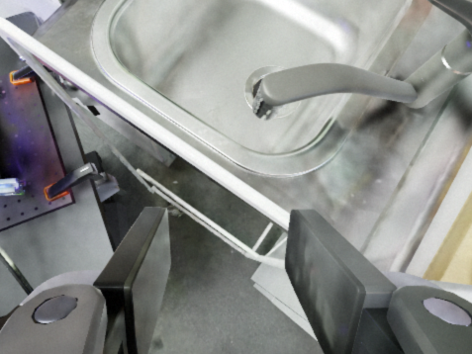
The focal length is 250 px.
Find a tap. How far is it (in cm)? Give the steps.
Location: (446, 63)
Edges: (443, 47), (464, 78)
Size in pixels = sqrt((464 - 443)**2 + (78 - 47)**2) = 37 px
Real size ~ 4.1 cm
Depth = focal length * real size / size in pixels = 250 * 4.1 / 37 = 27.7 cm
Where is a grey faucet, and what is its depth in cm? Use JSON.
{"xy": [316, 76], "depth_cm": 18.8}
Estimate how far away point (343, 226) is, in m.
0.307
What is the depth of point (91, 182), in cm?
48.0
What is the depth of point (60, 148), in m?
0.489
